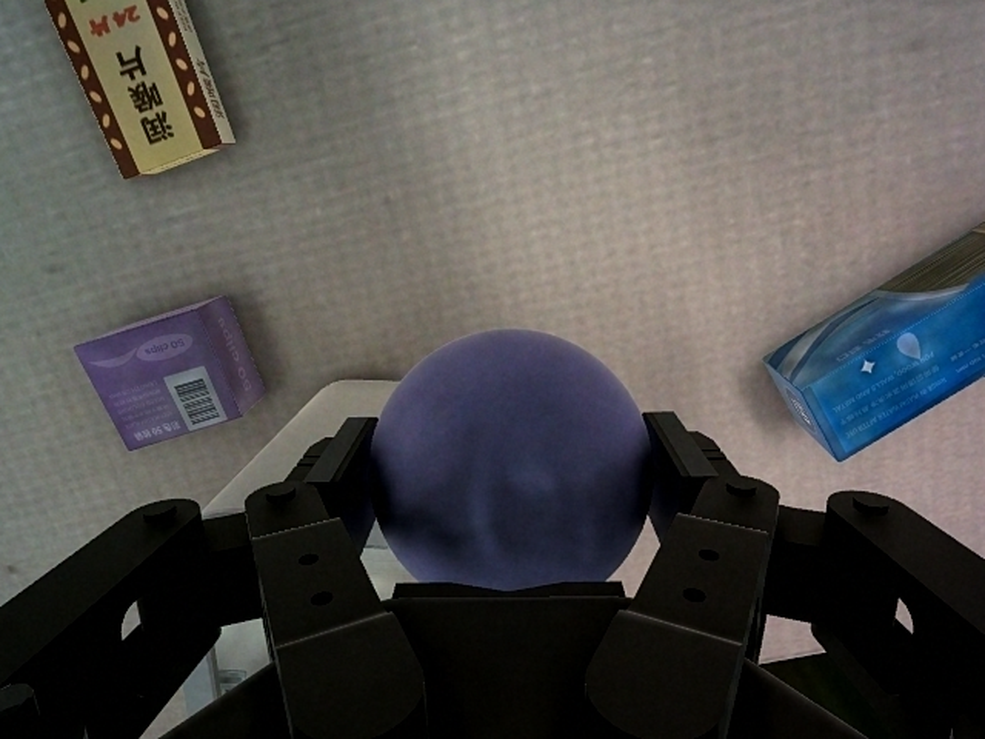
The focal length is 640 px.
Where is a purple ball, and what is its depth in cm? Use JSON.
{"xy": [524, 490], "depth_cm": 11.4}
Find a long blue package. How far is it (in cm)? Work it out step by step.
Position in the image: (853, 384)
Edges: (871, 291), (939, 403)
Apparent size = sqrt((939 - 871)^2 + (403 - 291)^2) = 131 px
Actual size: about 6.9 cm
Depth = focal length * actual size / apparent size = 640 * 6.9 / 131 = 33.7 cm
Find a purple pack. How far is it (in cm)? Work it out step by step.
Position in the image: (163, 376)
Edges: (152, 317), (190, 432)
Apparent size = sqrt((190 - 152)^2 + (432 - 317)^2) = 121 px
Actual size: about 6.6 cm
Depth = focal length * actual size / apparent size = 640 * 6.6 / 121 = 34.9 cm
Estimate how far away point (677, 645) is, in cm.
6.1
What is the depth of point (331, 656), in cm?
6.1
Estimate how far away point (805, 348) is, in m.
0.344
